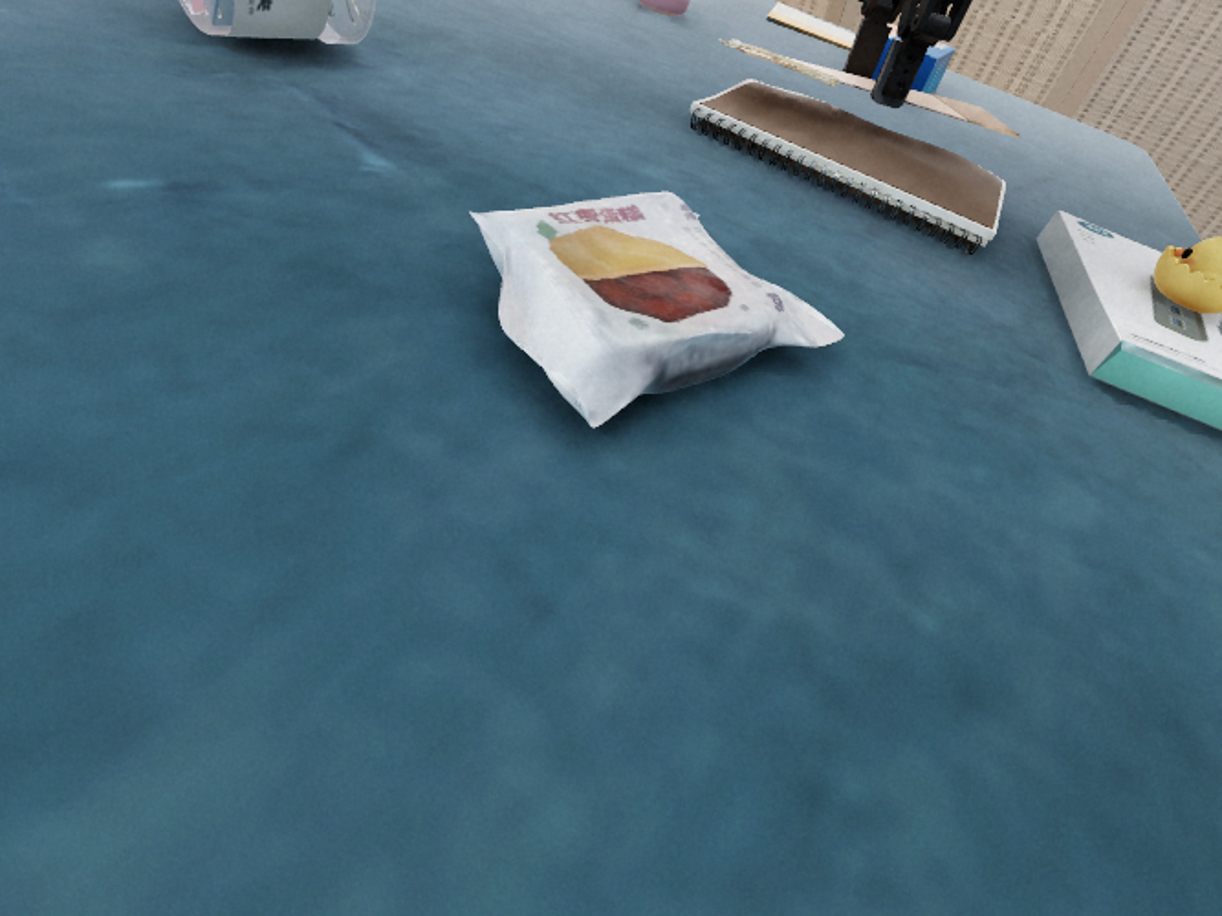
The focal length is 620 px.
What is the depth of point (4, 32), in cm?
25.5
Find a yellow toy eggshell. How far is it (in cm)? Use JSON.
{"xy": [1167, 266], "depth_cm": 32.9}
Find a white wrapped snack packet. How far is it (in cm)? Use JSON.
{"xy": [643, 310], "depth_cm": 18.0}
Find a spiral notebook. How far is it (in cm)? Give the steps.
Pixel: (927, 185)
Opposite edges: (717, 93), (998, 220)
Apparent size = sqrt((998 - 717)^2 + (220 - 93)^2) = 308 px
Actual size ≈ 20.3 cm
Distance from the camera = focal length * actual size / apparent size = 620 * 20.3 / 308 = 40.9 cm
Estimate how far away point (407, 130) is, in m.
0.289
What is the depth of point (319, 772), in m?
0.099
